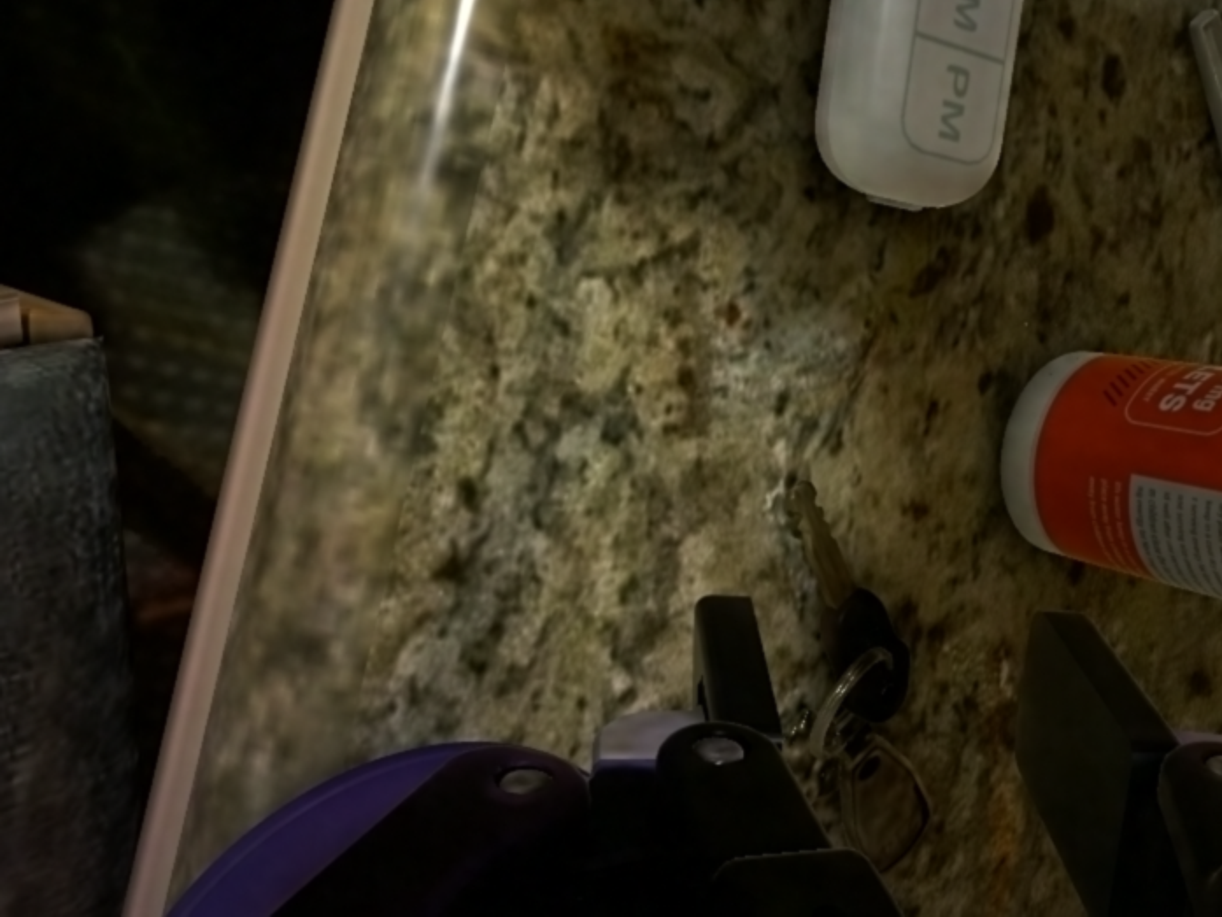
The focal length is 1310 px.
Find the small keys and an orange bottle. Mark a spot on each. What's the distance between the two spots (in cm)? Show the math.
Small keys: at (868, 644), depth ≈ 28.4 cm
Orange bottle: at (1219, 483), depth ≈ 26.5 cm
Offset across the image ≈ 7.7 cm
Depth offset = 28.4 - 26.5 = 1.9 cm
Total distance = √(offset across the image² + depth offset²) = √(7.7² + 1.9²) = 7.9 cm
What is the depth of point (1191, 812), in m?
0.114
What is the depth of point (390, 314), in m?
0.222
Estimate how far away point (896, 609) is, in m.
0.299
